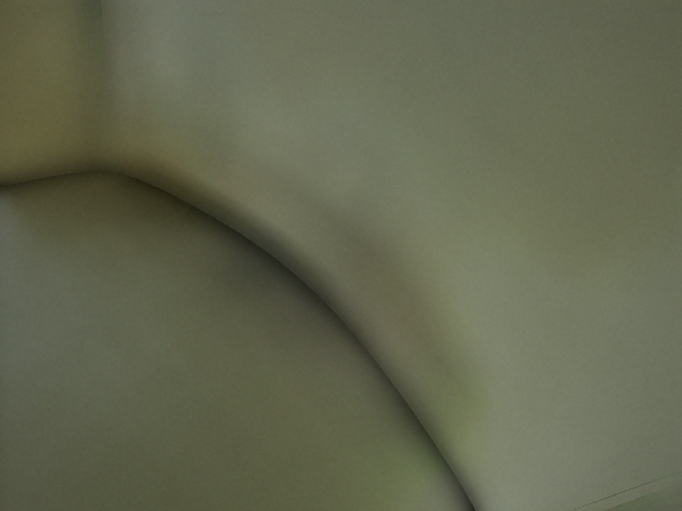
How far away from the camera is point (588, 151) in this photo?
4.12 inches

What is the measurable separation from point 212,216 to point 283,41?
77 millimetres

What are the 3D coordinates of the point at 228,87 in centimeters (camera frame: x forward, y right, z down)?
(16.3, -3.7, -5.6)

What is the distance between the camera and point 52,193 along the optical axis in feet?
0.594

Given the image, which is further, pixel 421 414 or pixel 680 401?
pixel 421 414

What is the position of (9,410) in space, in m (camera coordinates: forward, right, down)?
(0.128, -0.086, 0.040)

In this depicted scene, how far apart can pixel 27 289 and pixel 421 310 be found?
0.122 meters

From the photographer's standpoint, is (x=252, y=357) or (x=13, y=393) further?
(x=252, y=357)

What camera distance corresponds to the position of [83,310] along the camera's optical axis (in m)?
0.153

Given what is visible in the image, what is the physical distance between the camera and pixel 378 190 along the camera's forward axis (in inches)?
5.90

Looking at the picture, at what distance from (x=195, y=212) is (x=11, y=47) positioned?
0.078m

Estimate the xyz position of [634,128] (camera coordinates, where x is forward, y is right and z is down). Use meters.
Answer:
(0.097, 0.058, -0.025)

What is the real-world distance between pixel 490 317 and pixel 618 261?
3.7cm

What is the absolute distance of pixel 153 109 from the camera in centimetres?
17.9

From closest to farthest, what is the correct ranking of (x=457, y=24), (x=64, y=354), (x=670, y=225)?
(x=670, y=225) → (x=457, y=24) → (x=64, y=354)

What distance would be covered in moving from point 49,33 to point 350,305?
0.432 feet

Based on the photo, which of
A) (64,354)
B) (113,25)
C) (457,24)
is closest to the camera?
(457,24)

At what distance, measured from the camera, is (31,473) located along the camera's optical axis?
0.119 metres

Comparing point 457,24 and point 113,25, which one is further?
point 113,25

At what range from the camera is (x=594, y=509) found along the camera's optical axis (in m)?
0.112

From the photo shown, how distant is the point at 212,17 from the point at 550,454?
0.157 metres

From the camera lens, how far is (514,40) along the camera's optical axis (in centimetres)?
11.1

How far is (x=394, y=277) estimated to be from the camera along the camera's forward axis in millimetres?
156
